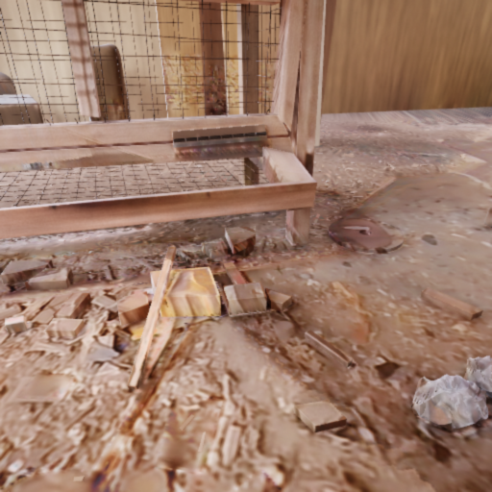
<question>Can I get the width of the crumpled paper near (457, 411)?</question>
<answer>About 1.9 inches across.</answer>
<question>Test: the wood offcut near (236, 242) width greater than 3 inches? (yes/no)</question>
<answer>no</answer>
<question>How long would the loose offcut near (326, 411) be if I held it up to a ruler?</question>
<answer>1.1 inches end to end.</answer>
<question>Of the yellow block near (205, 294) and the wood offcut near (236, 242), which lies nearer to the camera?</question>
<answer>The nearer one is the yellow block.</answer>
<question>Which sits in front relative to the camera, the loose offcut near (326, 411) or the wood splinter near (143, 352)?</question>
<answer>The loose offcut is nearer.</answer>
